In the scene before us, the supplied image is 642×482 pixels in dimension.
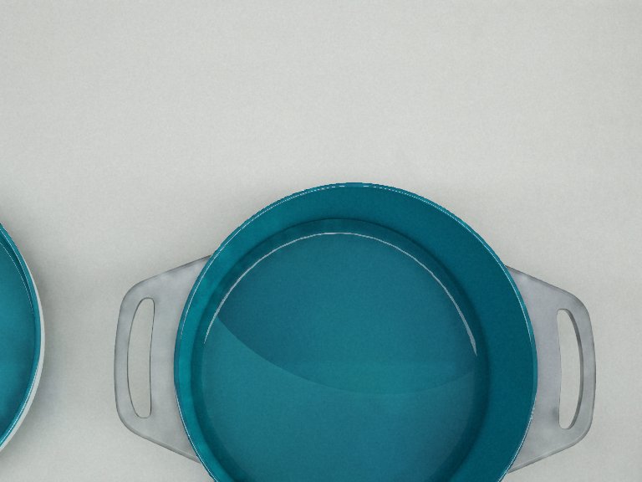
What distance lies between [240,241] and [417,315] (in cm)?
8.7

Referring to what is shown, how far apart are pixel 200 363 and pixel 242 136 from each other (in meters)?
0.080

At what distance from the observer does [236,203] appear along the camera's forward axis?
726mm

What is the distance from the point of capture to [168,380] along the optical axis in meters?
0.640

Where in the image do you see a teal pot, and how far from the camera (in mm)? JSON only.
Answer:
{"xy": [317, 296], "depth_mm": 725}

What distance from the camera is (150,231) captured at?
28.50 inches

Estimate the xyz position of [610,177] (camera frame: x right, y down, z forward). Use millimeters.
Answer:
(102, -22, 734)

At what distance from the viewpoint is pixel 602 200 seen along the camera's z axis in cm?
73.3

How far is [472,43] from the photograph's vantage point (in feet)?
2.415

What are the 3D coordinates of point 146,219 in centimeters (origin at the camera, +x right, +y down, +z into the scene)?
(-6.0, -0.7, 72.4)

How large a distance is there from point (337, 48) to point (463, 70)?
45 millimetres

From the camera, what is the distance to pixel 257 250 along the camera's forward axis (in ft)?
2.375

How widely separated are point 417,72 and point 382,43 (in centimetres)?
1.6

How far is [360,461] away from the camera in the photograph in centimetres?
71.9

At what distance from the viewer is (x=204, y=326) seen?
2.362ft
